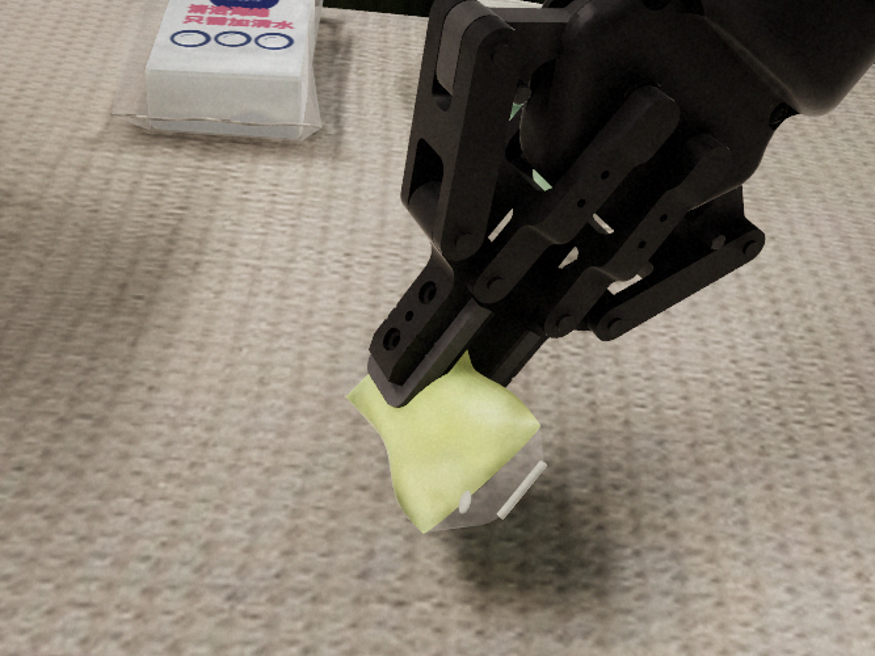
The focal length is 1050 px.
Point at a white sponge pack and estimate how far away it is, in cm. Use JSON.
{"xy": [263, 80], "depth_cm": 46.7}
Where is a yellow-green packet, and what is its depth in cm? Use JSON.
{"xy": [493, 437], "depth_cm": 26.7}
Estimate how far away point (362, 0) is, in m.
0.92
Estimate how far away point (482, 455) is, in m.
0.27
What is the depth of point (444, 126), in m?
0.24
